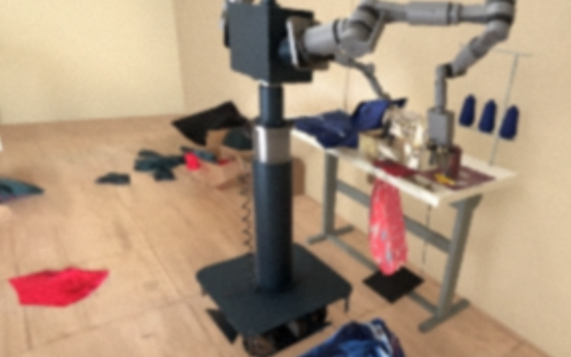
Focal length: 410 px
Input: Which one is more distant from the lens: the cardboard box located at 205,177 or the red cloth located at 77,285?
A: the cardboard box
B: the red cloth
Output: A
Input: Does the camera see the point at 329,47 at a greater distance than the point at 421,137?
A: No
B: Yes
Output: A
Input: Depth estimate for the point at 261,223, please.
A: 165 cm
B: 112 cm
Output: A
